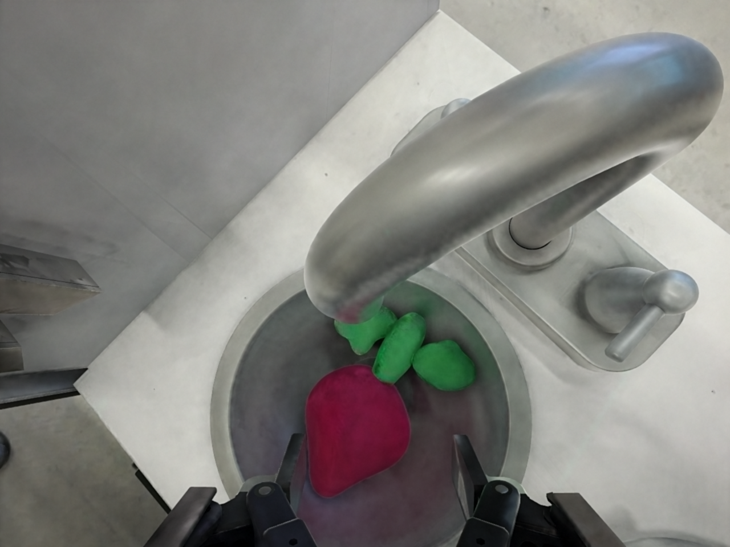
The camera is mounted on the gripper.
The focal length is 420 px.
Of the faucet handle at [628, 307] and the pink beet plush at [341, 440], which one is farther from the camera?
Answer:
The pink beet plush
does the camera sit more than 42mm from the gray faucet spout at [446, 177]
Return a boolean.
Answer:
True
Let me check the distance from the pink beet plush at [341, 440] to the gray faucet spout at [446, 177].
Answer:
190mm
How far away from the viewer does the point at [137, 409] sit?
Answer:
232mm
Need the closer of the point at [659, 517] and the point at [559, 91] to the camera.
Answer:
The point at [559, 91]
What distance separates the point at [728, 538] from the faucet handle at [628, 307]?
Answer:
126mm
